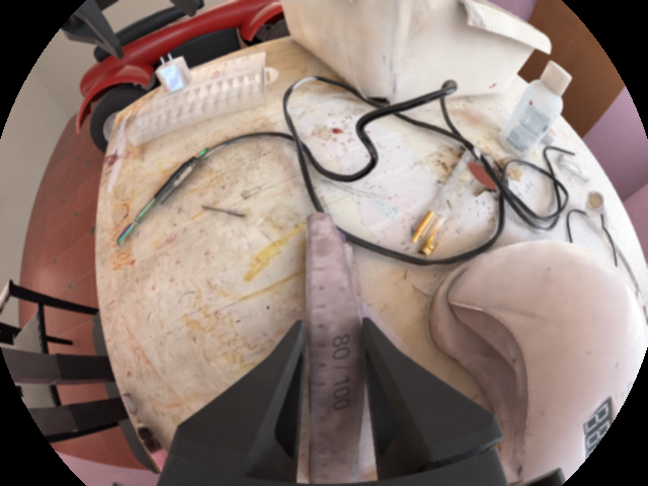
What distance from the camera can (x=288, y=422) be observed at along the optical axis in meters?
0.074

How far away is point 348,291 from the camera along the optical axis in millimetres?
113

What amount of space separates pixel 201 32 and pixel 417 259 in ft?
5.508

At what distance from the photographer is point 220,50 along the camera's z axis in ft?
3.408

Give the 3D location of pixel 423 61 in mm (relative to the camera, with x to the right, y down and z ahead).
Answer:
(87, -159, 149)

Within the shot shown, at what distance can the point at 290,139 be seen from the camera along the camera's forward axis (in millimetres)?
185

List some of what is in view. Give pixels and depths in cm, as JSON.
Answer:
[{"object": "greyish mauve nail file", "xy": [334, 375], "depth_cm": 9.9}, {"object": "clear plastic tray", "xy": [134, 138], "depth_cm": 18.8}, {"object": "white plug adapter", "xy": [173, 74], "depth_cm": 21.3}, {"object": "clear nail art brush", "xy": [419, 232], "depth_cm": 14.8}, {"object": "chair", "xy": [73, 306], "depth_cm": 53.2}, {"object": "white plastic bottle", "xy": [523, 131], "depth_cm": 15.6}]

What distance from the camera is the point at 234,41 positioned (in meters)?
1.024

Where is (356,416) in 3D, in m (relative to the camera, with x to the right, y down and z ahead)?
(0.016, 0.084, 0.091)

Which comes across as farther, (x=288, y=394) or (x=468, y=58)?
(x=468, y=58)

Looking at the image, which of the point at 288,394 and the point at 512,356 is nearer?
the point at 288,394

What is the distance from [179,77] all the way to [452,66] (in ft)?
1.098

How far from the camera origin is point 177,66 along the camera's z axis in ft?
0.674

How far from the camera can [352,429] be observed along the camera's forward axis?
3.46 inches

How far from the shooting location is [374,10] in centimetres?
10.7

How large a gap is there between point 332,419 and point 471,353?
0.319ft

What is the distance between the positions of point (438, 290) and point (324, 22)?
26.5 cm

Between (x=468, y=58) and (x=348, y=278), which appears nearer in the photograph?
(x=348, y=278)
